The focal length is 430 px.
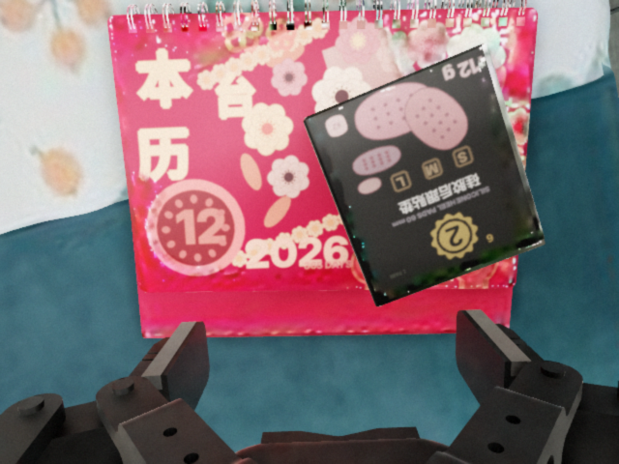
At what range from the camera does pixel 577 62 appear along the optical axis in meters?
0.224

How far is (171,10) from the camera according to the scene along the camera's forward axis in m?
0.218

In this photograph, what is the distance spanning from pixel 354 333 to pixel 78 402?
0.177 m

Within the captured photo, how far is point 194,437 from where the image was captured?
0.249 ft

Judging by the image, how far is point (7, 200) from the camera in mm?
239

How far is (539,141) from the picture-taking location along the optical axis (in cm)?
23.3

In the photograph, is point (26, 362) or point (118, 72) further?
point (26, 362)

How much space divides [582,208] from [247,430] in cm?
24.0

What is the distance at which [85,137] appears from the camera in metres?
0.231

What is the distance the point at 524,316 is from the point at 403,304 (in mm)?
75

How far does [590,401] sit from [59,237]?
0.256 meters

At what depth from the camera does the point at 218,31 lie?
0.209 meters

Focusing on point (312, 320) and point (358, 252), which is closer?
point (358, 252)

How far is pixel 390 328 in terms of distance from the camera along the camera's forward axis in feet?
0.817

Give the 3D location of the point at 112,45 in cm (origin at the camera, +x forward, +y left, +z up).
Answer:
(21.0, 9.7, 9.1)

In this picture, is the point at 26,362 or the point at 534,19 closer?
the point at 534,19

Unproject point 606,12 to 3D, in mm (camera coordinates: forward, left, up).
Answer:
(221, -153, 114)
